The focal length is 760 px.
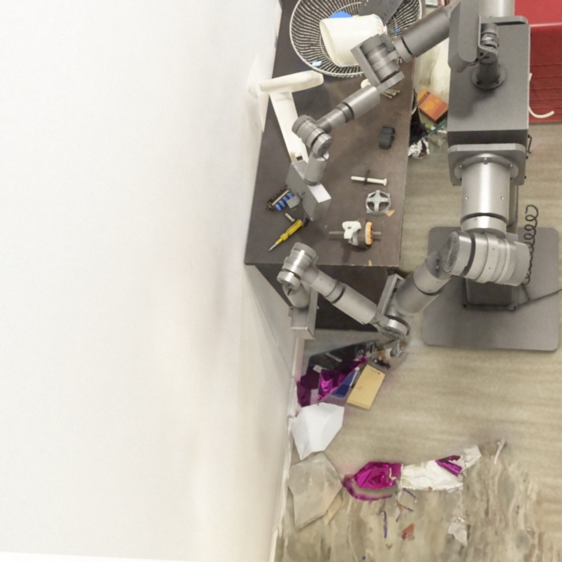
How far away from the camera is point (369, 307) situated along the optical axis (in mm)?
1878

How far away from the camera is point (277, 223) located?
7.581 feet

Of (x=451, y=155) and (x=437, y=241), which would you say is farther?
(x=437, y=241)

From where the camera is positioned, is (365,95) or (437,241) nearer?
(365,95)

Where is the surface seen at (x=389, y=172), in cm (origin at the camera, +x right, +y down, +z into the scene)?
(32.5, -32.5, 227.6)

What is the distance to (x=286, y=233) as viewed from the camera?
7.470 feet

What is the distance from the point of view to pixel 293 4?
8.521 feet

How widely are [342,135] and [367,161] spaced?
128 millimetres

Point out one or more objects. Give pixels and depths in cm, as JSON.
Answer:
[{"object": "white paper sheet", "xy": [321, 423], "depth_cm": 281.3}, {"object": "translucent plastic sheet", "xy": [322, 481], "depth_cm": 276.4}, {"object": "fan motor", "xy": [364, 229], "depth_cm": 215.3}, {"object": "purple foil wrap", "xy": [331, 383], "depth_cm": 280.8}]

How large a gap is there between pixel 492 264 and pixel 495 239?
0.183 feet

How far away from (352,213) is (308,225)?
137mm

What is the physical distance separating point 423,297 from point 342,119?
0.552 meters

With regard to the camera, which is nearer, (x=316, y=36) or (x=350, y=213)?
(x=350, y=213)

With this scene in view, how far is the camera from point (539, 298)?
2790 millimetres

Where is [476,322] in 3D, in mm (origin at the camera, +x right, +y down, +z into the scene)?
(727, 156, 2826)

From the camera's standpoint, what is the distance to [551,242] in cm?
286.2

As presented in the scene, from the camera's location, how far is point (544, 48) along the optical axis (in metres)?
2.507

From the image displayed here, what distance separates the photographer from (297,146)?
7.622 ft
